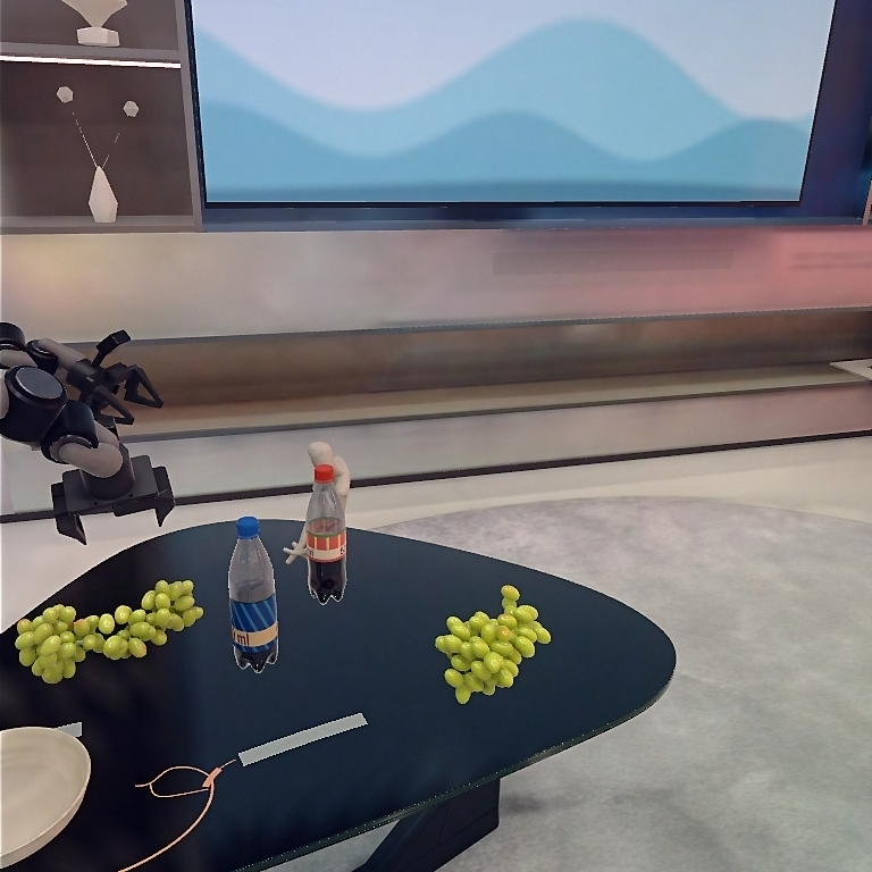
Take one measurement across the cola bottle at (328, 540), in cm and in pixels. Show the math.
Real size ≈ 6.3 cm
Endpoints: (306, 542), (346, 540)
Apparent size = √((346 - 306)² + (542 - 540)²) = 40 px
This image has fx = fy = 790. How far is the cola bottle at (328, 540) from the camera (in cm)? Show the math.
Depth = focal length · real size / apparent size = 790 · 6.3 / 40 = 124.4 cm
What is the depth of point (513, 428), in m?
2.714
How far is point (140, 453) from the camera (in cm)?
237.9
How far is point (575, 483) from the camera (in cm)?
270.2
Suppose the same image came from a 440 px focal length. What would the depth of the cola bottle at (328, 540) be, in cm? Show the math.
Depth = focal length · real size / apparent size = 440 · 6.3 / 40 = 69.3 cm
